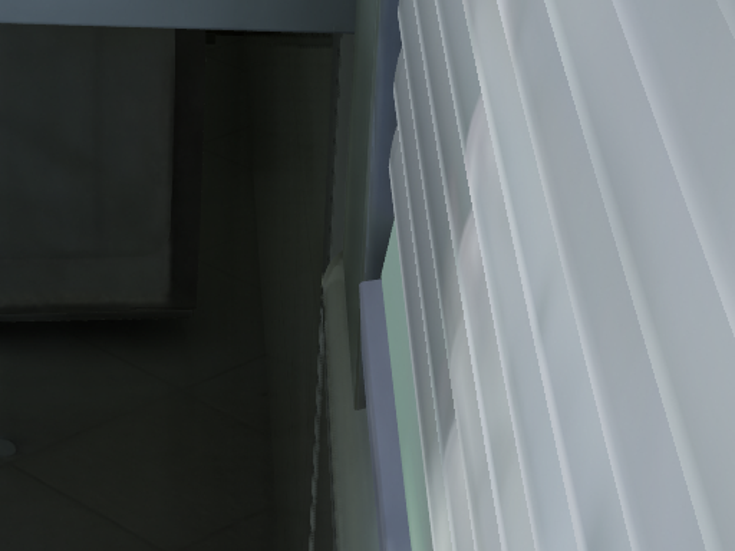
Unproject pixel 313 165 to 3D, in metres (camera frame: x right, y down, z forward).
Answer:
(-0.020, -0.040, 0.961)

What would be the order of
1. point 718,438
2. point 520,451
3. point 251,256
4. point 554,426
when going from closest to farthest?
point 718,438, point 554,426, point 520,451, point 251,256

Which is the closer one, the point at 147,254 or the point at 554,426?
the point at 554,426

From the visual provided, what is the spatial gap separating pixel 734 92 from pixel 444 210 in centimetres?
28.5

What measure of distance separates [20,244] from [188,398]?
113mm

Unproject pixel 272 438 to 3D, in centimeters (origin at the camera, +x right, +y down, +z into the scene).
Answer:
(-4.5, 7.7, 124.8)

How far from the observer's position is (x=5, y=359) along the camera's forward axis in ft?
4.30

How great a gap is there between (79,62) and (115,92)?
0.02 meters

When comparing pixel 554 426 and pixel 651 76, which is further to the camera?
pixel 554 426

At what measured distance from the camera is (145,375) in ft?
4.28

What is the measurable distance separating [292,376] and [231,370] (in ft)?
0.77

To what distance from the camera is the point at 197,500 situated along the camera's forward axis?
1.20 m

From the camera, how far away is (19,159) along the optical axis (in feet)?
4.19

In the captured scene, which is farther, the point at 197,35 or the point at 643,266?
the point at 197,35

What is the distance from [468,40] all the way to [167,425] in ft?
2.63

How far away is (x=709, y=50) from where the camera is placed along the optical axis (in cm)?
23.7

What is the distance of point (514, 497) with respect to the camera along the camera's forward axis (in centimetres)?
37.5

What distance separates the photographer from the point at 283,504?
113.3cm

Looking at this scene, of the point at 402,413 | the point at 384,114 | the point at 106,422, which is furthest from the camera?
the point at 106,422

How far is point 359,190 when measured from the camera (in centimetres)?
71.7

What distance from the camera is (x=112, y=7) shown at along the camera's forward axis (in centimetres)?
76.4

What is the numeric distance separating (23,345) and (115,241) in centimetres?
7.4

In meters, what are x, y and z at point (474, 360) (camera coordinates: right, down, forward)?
(0.017, 0.014, 0.429)
